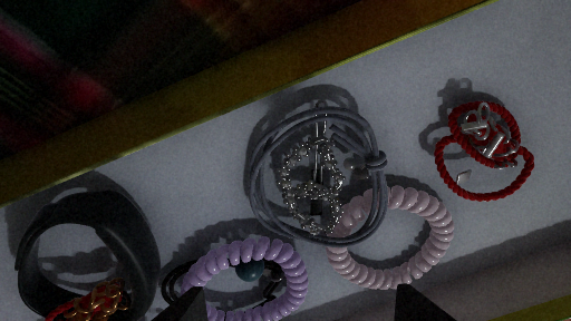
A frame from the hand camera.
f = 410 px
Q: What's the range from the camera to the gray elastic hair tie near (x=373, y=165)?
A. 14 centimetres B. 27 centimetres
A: A
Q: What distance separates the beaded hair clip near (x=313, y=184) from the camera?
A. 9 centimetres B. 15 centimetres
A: B
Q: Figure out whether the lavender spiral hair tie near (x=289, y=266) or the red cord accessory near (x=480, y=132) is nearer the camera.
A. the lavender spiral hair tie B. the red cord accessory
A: B
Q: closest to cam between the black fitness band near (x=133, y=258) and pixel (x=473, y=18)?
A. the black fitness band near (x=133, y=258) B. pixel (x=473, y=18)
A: B
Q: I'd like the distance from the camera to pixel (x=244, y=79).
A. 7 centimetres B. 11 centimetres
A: B
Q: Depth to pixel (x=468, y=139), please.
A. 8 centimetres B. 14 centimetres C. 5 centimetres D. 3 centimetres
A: B
